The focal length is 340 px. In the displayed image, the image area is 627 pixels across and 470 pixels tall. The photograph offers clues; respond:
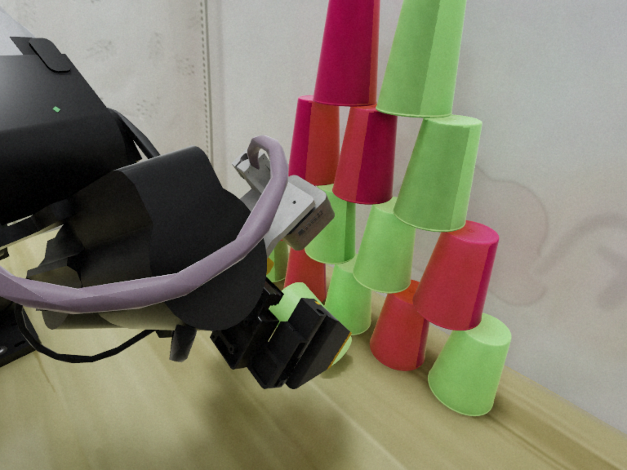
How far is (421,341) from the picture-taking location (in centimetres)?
36.2

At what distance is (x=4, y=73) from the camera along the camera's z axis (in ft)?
0.477

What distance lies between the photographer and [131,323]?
5.37 inches

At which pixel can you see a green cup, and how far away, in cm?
(407,73), 26.1 cm

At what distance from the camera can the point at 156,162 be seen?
11.7cm

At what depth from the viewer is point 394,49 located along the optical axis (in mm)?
267

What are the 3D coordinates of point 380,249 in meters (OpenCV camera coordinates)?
(0.063, 0.014, 0.335)

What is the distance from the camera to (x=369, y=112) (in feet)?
0.980

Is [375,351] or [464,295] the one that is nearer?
[464,295]

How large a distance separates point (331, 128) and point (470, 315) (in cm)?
21.5

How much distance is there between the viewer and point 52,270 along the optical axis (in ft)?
0.480

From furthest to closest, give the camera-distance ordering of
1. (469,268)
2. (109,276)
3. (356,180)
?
1. (356,180)
2. (469,268)
3. (109,276)

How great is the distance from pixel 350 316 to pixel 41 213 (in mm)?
325

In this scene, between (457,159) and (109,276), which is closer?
(109,276)

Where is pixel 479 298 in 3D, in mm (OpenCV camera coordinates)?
(139, 53, 302)

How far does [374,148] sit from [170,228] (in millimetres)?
232

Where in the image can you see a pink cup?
(362, 177)

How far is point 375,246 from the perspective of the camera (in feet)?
1.103

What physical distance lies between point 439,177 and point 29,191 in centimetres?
26.0
